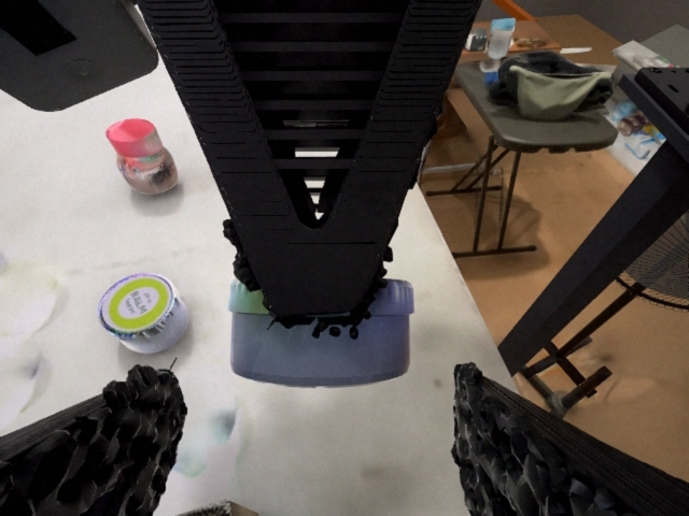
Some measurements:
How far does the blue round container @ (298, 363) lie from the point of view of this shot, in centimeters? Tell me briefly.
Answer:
The depth of the blue round container @ (298, 363) is 6.2 centimeters.
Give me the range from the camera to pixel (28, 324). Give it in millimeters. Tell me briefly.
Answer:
The distance from the camera to pixel (28, 324) is 222 millimeters.
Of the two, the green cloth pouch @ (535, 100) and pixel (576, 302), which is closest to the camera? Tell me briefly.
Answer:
Looking at the green cloth pouch @ (535, 100) and pixel (576, 302), the camera sits closer to pixel (576, 302).
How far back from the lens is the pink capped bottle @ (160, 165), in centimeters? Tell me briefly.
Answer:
The distance between the lens and the pink capped bottle @ (160, 165) is 27.4 centimeters.
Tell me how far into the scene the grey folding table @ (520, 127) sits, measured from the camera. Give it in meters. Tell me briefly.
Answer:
From where the picture was taken, the grey folding table @ (520, 127) is about 1.320 meters away.
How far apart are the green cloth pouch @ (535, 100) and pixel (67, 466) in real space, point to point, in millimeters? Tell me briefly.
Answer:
A straight line from the green cloth pouch @ (535, 100) to pixel (67, 466) would be 1538 millimeters long.
